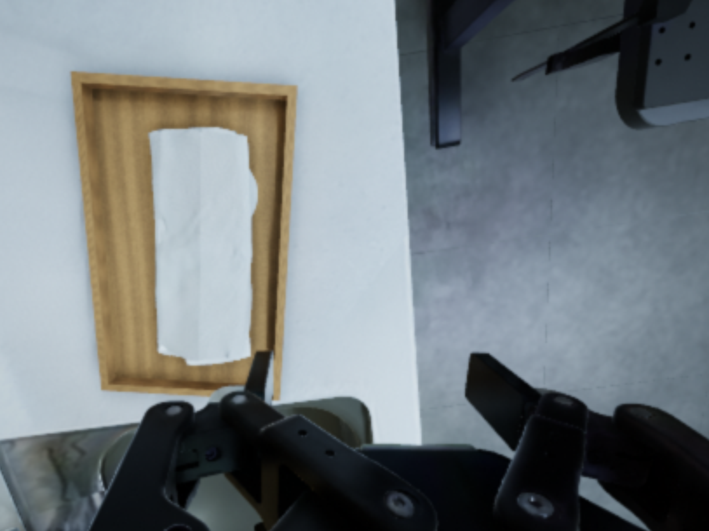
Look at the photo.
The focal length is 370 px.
### Which lies at the greater depth: the spot at <495, 267> or the white serviette seen at <216, 174>?
Options: the spot at <495, 267> | the white serviette seen at <216, 174>
the spot at <495, 267>

### Which lies at the greater depth: the spot at <232, 275> or the spot at <615, 403>?
Options: the spot at <615, 403> | the spot at <232, 275>
the spot at <615, 403>

### Which lies at the greater depth: the spot at <337, 260> or the spot at <190, 460>?
Options: the spot at <190, 460> | the spot at <337, 260>
the spot at <337, 260>

### Which lies at the greater depth: the wooden tray seen at <284, 253> or the spot at <255, 443>?
Options: the wooden tray seen at <284, 253> | the spot at <255, 443>
the wooden tray seen at <284, 253>

### What is the distance between the wooden tray seen at <284, 253> and the white serviette seen at <216, 174>, measured point to point?
Options: 5 cm | 9 cm
9 cm

### Find the distance between the spot at <641, 275> and the spot at <337, 260>.
Options: 456 cm | 310 cm | 210 cm | 143 cm
143 cm

### Does the gap between the lens and the spot at <641, 275> exceed 70 cm?
Options: Yes | No
Yes

